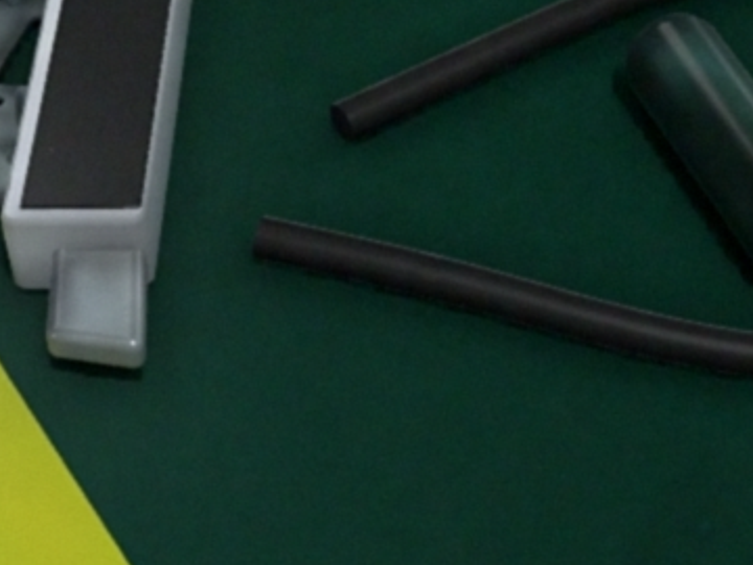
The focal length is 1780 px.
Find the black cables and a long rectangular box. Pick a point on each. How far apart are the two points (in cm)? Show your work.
Black cables: pixel (369, 252), depth ≈ 36.8 cm
Long rectangular box: pixel (113, 174), depth ≈ 35.5 cm
Offset in the image plane ≈ 5.2 cm
Depth offset = 36.8 − 35.5 = 1.3 cm
Straight-line distance = √(offset in the image plane² + depth offset²) = √(5.2² + 1.3²) = 5.4 cm
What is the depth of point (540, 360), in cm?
36.7
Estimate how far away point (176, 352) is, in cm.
35.7
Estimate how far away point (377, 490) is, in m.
0.342
